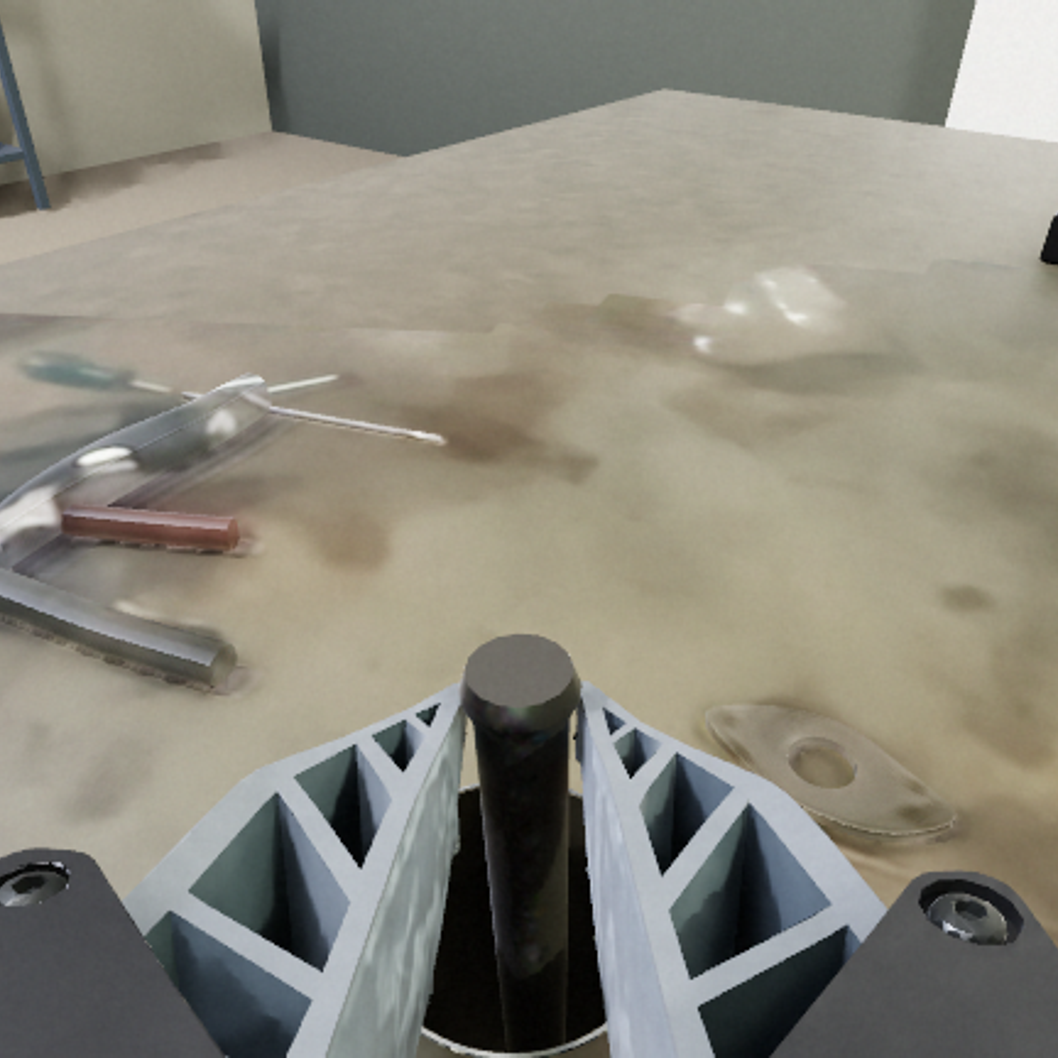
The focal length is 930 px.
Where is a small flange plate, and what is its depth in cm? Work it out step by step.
Location: (873, 809)
Opposite edges: (738, 705), (923, 839)
Apparent span = sqrt((923 - 738)^2 + (839 - 705)^2) = 228 px
Physical span ≈ 7.2 cm
Depth = focal length * physical span / apparent span = 930 * 7.2 / 228 = 29.4 cm
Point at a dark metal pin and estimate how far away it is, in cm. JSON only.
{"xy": [532, 860], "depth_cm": 12.0}
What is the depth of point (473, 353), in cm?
59.2
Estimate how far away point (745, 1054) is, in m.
0.063
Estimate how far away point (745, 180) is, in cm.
96.4
